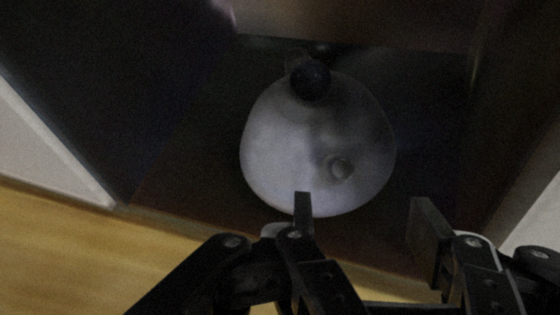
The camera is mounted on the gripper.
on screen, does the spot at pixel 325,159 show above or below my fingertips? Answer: The spot at pixel 325,159 appears above the fingertips in the image.
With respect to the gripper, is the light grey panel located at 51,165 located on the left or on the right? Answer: Left, judging by the image.
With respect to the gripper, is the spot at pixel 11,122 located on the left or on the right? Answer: Left, judging by the image.
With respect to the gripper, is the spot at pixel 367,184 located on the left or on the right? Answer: Right, judging by the image.
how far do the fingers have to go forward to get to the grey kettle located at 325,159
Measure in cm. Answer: About 9.4cm along the axis.
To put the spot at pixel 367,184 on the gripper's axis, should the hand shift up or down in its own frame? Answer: For pointing at the spot at pixel 367,184, the required vertical shift in gripper coordinates is down.
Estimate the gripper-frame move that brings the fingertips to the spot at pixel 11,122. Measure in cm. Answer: Measured from the fingertips in gripper coordinates, the spot at pixel 11,122 lies 22.9cm left, 2.0cm up and 9.9cm forward.
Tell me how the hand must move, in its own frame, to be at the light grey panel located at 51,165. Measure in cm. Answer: Move the gripper 22.8cm left, 2.3cm down and 13.2cm forward.
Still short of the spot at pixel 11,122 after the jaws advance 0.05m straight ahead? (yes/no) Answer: yes
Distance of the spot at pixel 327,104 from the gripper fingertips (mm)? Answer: Around 121mm, I'd say.
